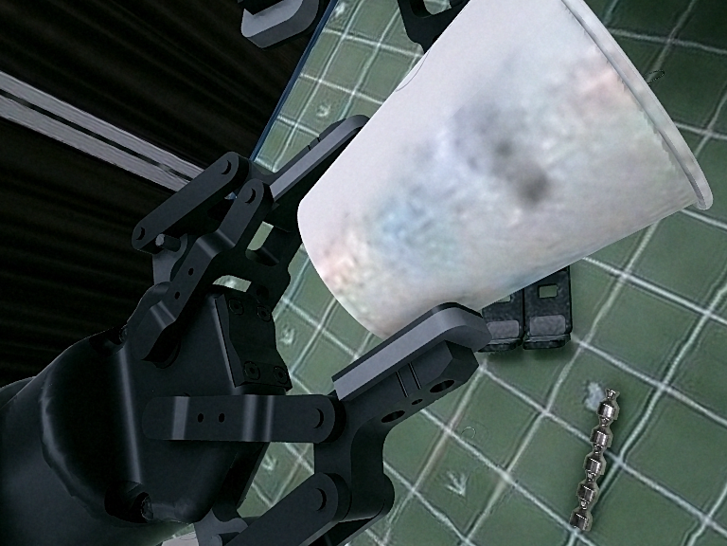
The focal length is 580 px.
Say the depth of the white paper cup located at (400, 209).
Roughly 13.0cm.
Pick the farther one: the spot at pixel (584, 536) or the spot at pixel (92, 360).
The spot at pixel (584, 536) is deeper.
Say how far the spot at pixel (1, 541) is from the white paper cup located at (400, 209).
About 16.9cm.
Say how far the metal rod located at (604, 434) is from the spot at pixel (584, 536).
Close to 5.9cm.
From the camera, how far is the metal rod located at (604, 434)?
Around 32.2cm.
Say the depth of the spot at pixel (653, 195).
I'd estimate 11.7cm.
